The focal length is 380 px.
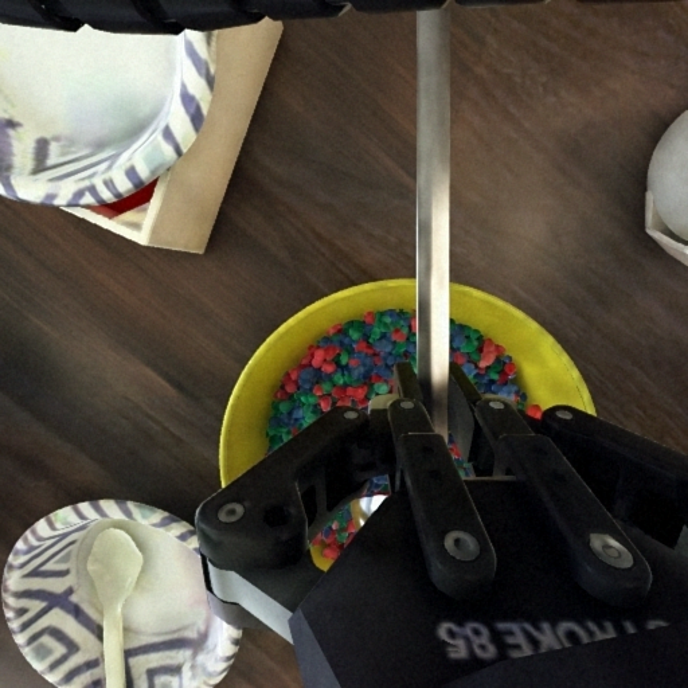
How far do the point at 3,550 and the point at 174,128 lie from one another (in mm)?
318

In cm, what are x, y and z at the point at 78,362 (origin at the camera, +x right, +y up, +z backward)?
(-17.2, -1.2, -24.7)

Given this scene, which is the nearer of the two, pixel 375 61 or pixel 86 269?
pixel 375 61

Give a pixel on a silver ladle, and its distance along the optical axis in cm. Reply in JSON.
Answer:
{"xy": [434, 133], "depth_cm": 14.5}

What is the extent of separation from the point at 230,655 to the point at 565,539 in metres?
0.254

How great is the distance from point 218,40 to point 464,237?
15.2 cm

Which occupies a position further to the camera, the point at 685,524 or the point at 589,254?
the point at 589,254

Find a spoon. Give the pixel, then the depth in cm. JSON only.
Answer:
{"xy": [122, 554], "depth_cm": 26.5}

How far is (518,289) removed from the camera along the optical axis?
0.743 ft

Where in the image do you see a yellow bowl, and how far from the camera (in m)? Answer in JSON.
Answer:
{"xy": [237, 437], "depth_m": 0.186}

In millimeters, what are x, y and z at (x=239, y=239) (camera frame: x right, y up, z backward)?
(-62, 62, -229)

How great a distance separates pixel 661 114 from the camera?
0.207m

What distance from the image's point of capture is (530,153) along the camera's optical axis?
0.701 feet

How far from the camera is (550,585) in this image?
6.6 cm

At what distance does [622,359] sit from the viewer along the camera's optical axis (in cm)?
23.1

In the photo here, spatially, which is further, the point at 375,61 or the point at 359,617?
the point at 375,61

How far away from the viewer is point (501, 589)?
66mm

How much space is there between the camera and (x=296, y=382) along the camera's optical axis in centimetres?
20.1

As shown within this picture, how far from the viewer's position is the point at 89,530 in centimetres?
26.1

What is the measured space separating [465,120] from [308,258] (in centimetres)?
11.6
